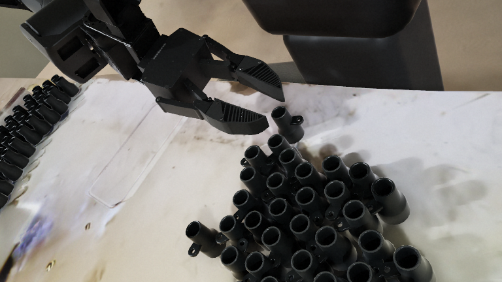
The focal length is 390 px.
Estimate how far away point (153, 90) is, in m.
0.44
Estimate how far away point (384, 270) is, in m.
0.28
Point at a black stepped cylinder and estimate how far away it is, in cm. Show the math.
Position in the image: (408, 261)
Edges: (383, 263), (430, 263)
Apparent size = 430 − 383 = 47 px
Physical size ≈ 3.3 cm
Depth = focal length × physical size / apparent size = 390 × 3.3 / 47 = 27.4 cm
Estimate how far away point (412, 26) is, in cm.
50.0
